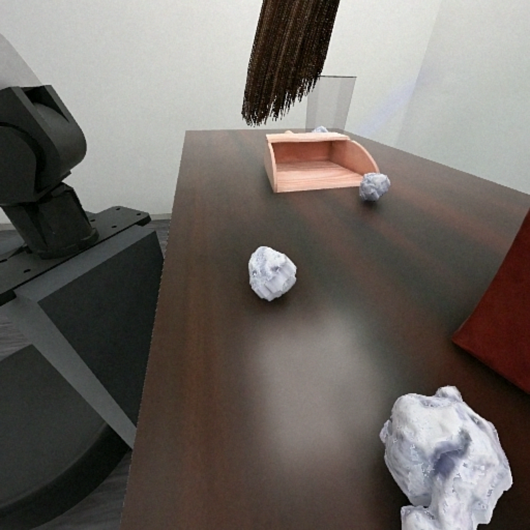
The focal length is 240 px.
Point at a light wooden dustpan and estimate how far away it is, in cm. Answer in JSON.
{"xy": [287, 167], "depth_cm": 52.1}
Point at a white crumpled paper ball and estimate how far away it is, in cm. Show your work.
Pixel: (447, 443)
Edge pixels: (391, 474), (501, 447)
Span in the image = sqrt((501 - 391)^2 + (474 - 447)^2) = 113 px
Real span: about 4.2 cm
Depth = focal length * real span / span in the image = 240 * 4.2 / 113 = 8.9 cm
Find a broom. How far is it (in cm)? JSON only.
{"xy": [287, 25], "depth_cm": 20.3}
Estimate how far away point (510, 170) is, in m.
1.172
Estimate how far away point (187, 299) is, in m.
0.213
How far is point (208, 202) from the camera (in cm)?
38.0
